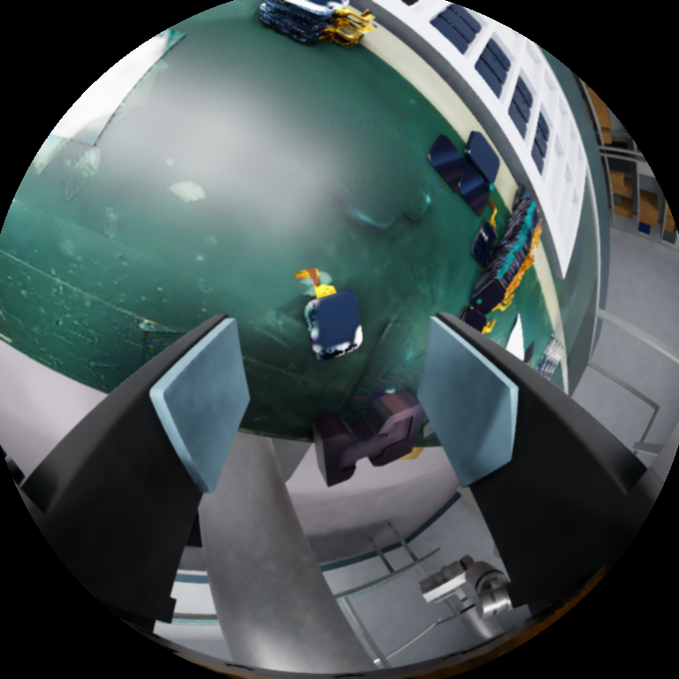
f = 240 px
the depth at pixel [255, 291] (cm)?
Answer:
13.8cm.
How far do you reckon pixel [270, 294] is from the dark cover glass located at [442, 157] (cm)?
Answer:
17.0cm.
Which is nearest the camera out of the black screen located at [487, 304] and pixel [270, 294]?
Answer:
Pixel [270, 294].
